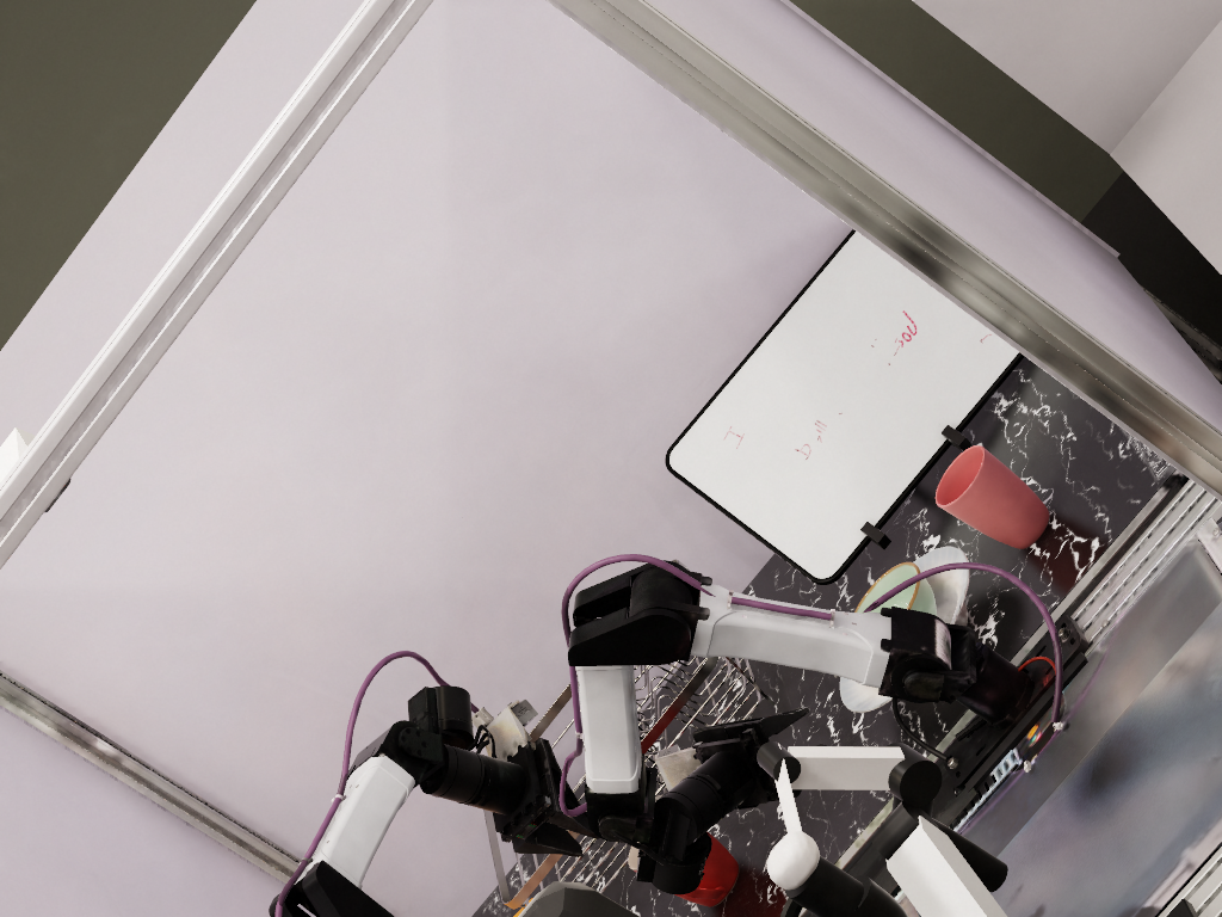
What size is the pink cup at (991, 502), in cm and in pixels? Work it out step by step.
Real span ≈ 12.3 cm
Opposite edges: (948, 466), (1036, 539)
Span in pixels = √((1036 - 948)² + (539 - 466)²) = 114 px
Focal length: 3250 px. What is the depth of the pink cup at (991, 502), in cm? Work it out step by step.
Depth = focal length × real span / span in pixels = 3250 × 12.3 / 114 = 350.7 cm
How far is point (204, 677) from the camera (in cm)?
405.3
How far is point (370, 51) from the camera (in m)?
2.70
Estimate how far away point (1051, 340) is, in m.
2.79
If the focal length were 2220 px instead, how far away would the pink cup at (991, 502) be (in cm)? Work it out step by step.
Depth = focal length × real span / span in pixels = 2220 × 12.3 / 114 = 239.5 cm
